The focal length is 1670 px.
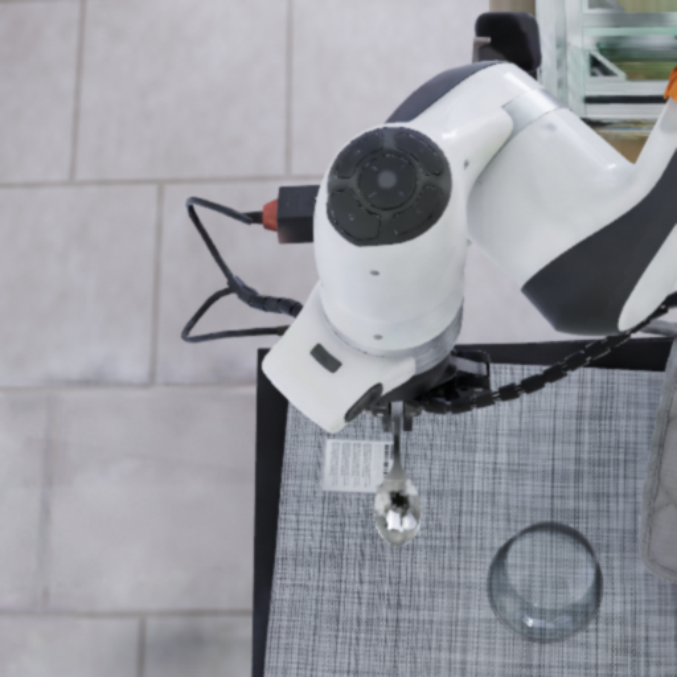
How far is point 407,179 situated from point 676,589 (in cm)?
58.6

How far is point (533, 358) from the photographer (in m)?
1.429

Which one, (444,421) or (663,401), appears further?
(444,421)

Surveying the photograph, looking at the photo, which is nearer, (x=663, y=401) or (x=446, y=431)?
(x=663, y=401)

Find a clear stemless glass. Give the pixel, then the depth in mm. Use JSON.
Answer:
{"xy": [552, 558], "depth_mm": 1349}

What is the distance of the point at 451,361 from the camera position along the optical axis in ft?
3.696

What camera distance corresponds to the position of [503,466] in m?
1.395

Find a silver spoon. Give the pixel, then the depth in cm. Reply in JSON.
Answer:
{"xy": [403, 508], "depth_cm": 120.2}

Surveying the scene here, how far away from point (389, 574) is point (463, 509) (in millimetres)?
82

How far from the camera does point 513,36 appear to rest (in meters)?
1.502

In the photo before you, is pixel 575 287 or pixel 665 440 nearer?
pixel 575 287

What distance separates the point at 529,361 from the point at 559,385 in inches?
1.35

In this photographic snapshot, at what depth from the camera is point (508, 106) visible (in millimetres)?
950

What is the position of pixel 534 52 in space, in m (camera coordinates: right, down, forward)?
(0.176, -0.257, 1.496)

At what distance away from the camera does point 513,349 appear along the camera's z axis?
4.701 ft

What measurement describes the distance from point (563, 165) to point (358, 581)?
0.536 m

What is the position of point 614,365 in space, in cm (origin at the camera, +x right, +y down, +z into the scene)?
(23.5, 2.3, 142.3)

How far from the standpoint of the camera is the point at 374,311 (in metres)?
0.950

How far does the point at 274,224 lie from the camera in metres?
1.095
